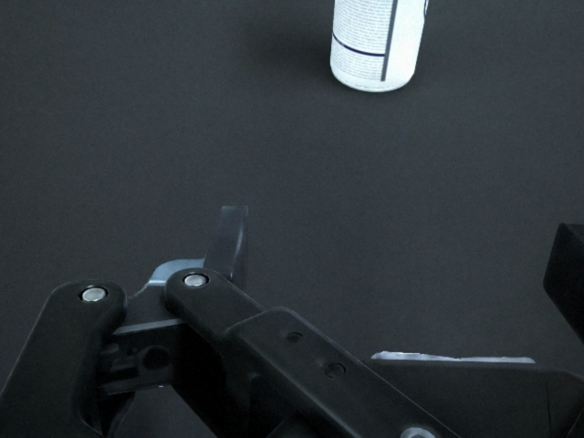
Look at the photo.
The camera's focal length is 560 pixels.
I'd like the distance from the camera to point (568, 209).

0.308 meters

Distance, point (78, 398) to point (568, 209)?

0.292 meters

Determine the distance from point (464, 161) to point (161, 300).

0.259 meters

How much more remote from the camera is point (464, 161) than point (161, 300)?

0.218 meters

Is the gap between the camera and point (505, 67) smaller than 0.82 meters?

Yes

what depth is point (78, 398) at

0.083 meters

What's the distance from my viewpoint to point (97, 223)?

0.294 meters

